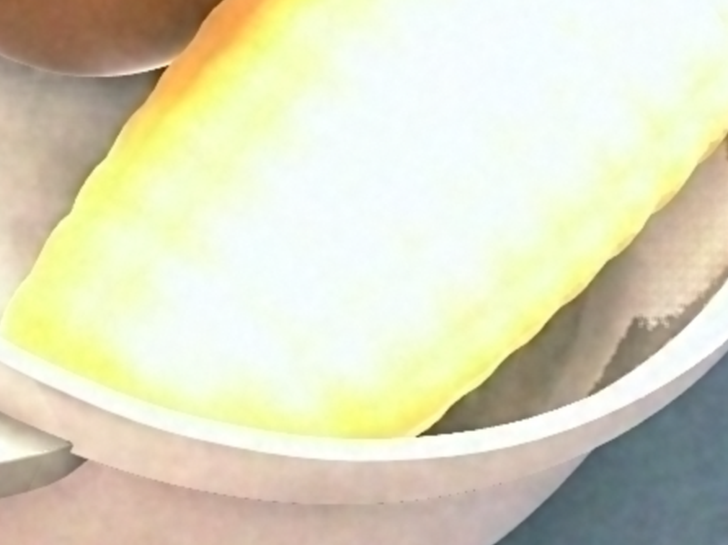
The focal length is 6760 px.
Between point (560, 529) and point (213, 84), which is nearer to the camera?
point (213, 84)

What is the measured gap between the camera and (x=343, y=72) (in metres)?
0.598

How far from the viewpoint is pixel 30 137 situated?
64.6 cm

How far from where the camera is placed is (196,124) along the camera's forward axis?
0.602 metres

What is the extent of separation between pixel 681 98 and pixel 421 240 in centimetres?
2.9

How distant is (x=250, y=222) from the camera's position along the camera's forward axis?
59.6cm

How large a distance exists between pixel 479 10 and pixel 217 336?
1.46 inches

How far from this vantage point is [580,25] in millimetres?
600

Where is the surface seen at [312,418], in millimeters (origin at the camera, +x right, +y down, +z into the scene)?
(-5, 13, 599)

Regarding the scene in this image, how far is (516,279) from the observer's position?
606 mm

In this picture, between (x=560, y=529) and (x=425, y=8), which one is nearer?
(x=425, y=8)

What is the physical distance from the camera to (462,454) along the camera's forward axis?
57.9 cm

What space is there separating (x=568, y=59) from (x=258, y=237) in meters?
0.032

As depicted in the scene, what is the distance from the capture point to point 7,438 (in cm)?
57.4

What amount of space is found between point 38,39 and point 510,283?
54 mm

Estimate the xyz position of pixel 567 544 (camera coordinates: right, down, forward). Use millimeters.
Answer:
(19, 26, 648)

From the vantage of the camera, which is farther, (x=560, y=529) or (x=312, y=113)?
(x=560, y=529)
